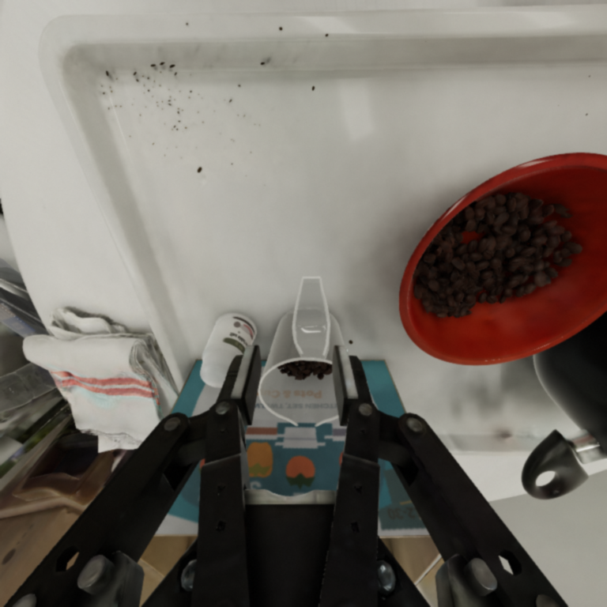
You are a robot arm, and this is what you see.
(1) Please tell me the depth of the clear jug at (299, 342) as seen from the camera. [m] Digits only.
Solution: 0.168
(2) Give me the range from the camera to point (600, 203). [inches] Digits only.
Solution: 6.4
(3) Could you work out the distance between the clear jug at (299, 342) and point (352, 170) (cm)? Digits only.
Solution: 13.9
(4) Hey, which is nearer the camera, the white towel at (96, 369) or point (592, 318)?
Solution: point (592, 318)
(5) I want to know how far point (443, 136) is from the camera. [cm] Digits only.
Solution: 17.8
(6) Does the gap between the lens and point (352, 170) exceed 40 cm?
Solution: No.
